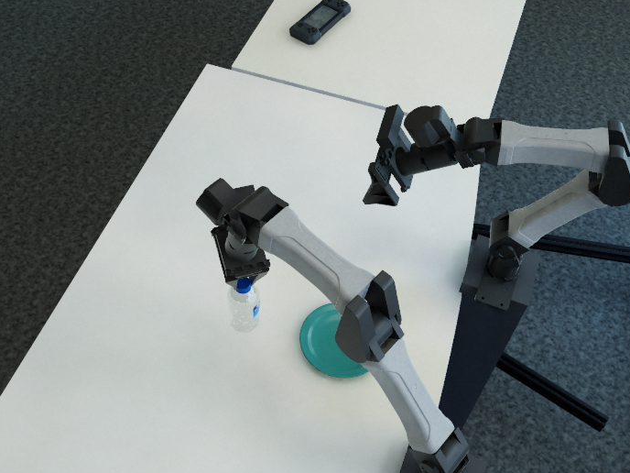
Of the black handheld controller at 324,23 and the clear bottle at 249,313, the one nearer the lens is the clear bottle.
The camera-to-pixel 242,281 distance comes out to 1.44 m.
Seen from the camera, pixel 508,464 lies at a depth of 2.22 m.
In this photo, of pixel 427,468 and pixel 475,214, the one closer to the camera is pixel 427,468.
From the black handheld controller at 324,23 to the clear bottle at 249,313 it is 1.00 m.
